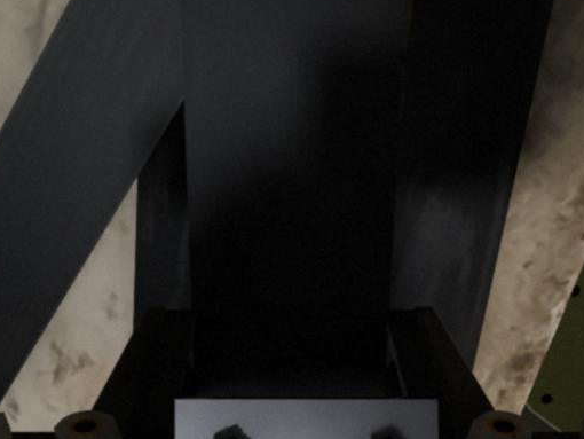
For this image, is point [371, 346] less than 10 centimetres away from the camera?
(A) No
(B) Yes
A

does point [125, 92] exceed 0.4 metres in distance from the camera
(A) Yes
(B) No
B

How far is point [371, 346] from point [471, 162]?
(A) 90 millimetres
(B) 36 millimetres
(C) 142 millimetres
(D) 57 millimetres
C

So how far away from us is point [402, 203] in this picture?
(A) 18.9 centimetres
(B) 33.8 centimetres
B

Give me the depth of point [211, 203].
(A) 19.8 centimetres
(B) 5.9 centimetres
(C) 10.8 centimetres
A

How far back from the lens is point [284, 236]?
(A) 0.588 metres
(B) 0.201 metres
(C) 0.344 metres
B

